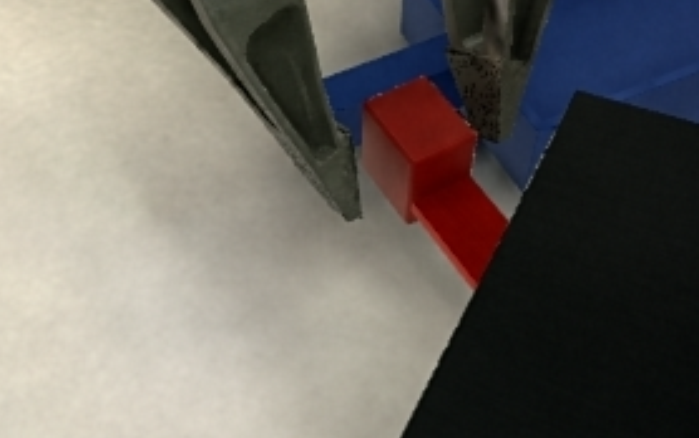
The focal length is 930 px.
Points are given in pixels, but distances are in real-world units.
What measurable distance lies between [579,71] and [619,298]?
7.00 inches

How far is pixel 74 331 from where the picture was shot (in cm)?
25.4

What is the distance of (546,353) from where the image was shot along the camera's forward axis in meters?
0.14

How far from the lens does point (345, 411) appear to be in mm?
240

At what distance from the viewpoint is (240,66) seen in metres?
0.19

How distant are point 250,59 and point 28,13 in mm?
181

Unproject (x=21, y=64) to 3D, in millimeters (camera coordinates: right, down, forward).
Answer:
(-116, -55, 322)

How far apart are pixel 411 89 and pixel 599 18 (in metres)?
0.12

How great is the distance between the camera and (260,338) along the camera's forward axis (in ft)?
0.83

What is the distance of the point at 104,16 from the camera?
33.7 cm

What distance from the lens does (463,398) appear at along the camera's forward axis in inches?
5.20

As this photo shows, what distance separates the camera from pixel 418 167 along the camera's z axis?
0.715 ft

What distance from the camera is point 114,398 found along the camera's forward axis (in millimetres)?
241

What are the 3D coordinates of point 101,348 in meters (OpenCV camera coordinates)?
(-0.069, 0.036, 0.251)

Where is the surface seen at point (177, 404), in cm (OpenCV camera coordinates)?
(-4.6, 4.9, 24.0)
